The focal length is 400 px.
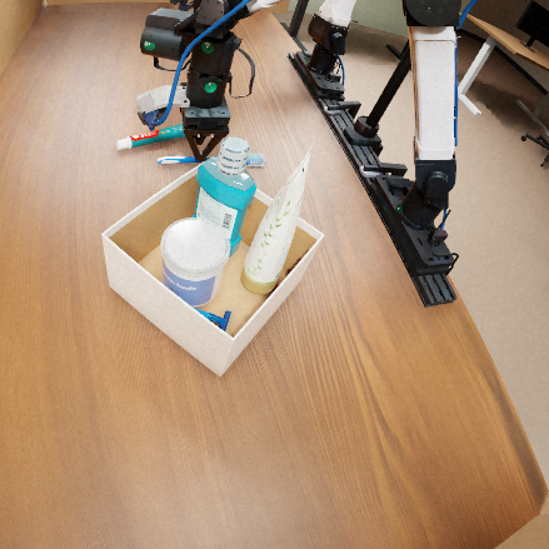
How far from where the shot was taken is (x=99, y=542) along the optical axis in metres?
0.31

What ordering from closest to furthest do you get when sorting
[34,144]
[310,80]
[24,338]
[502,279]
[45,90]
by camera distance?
[24,338] → [34,144] → [45,90] → [310,80] → [502,279]

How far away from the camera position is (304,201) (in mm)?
656

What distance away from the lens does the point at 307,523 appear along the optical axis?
37.2cm

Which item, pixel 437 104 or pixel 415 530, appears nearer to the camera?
pixel 415 530

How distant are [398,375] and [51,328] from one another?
449 millimetres

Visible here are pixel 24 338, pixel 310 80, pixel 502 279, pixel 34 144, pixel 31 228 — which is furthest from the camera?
pixel 502 279

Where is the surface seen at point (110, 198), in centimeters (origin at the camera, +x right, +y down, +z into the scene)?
(-24.7, -11.5, 55.9)

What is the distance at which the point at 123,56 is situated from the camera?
0.81 metres

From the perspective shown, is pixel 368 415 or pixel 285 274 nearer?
pixel 368 415

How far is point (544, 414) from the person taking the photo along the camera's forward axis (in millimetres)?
1420

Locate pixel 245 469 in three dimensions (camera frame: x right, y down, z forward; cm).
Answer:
(-3.3, 21.0, 39.4)

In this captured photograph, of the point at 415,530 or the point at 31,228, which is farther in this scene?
the point at 31,228

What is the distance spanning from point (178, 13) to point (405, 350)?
564 mm

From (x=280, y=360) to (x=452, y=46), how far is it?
0.44 meters

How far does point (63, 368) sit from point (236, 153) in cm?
31.0

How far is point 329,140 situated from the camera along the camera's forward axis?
787 mm

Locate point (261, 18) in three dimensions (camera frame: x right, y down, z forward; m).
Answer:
(-0.052, -0.866, 1.157)

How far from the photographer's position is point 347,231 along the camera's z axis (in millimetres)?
641

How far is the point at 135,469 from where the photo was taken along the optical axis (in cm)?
36.5

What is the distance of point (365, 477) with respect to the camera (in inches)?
16.43

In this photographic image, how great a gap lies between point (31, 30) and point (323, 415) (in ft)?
3.89

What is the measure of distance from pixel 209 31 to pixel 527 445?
725 millimetres
